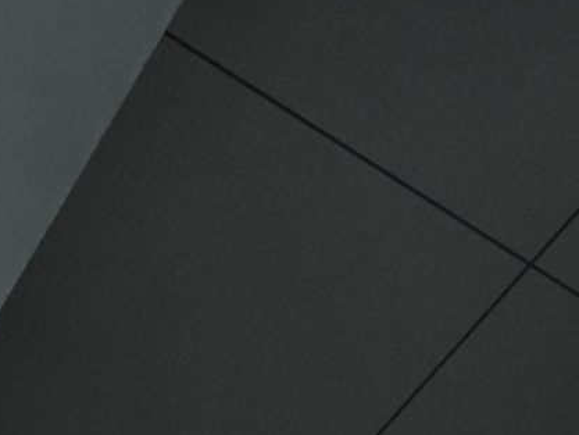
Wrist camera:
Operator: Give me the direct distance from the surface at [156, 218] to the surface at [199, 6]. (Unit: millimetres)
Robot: 197 millimetres.
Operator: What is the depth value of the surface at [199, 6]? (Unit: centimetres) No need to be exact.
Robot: 93 centimetres.
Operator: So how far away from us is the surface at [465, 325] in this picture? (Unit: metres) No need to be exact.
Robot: 1.09 metres.
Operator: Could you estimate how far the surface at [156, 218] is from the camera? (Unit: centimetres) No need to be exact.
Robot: 101 centimetres.
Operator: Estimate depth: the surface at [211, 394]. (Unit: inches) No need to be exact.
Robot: 43 inches.
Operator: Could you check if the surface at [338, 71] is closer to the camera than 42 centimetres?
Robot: No.
